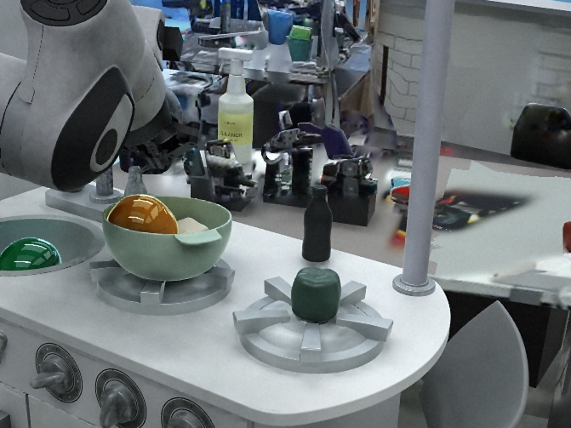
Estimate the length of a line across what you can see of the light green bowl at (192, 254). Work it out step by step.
True size ≈ 11.2 cm
Edge pixels: (103, 232), (227, 244)
Size in the image = √((227 − 103)² + (244 − 232)²) = 125 px
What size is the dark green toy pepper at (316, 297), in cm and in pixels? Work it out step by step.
True size ≈ 4.9 cm
Edge pixels: (316, 267), (316, 321)
Size in the image = 321 − 267 = 54 px
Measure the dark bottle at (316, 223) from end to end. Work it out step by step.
True size ≈ 8.3 cm
Edge pixels: (315, 262), (319, 184)
Size in the image = √((319 − 315)² + (262 − 184)²) = 78 px
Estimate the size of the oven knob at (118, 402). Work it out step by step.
True size ≈ 3.3 cm
Edge pixels: (116, 422), (120, 384)
Size in the image = √((120 − 116)² + (422 − 384)²) = 38 px
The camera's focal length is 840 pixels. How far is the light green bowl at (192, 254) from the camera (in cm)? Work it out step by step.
Distance = focal length × true size / size in the image = 840 × 11.2 / 125 = 75.3 cm
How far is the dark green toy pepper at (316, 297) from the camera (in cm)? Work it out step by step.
Distance = focal length × true size / size in the image = 840 × 4.9 / 54 = 76.2 cm
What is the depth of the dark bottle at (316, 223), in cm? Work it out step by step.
Distance = focal length × true size / size in the image = 840 × 8.3 / 78 = 89.4 cm
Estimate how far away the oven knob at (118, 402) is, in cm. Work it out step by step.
Distance = focal length × true size / size in the image = 840 × 3.3 / 38 = 72.9 cm
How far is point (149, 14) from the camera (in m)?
0.818
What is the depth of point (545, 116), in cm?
209.6
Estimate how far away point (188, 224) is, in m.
0.810
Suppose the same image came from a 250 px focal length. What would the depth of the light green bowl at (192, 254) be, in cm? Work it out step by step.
Distance = focal length × true size / size in the image = 250 × 11.2 / 125 = 22.4 cm
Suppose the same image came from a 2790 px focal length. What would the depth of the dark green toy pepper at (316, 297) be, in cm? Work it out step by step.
Distance = focal length × true size / size in the image = 2790 × 4.9 / 54 = 253.2 cm
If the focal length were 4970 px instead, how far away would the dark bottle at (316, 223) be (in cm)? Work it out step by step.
Distance = focal length × true size / size in the image = 4970 × 8.3 / 78 = 528.9 cm
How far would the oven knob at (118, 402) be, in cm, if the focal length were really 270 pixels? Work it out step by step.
Distance = focal length × true size / size in the image = 270 × 3.3 / 38 = 23.4 cm
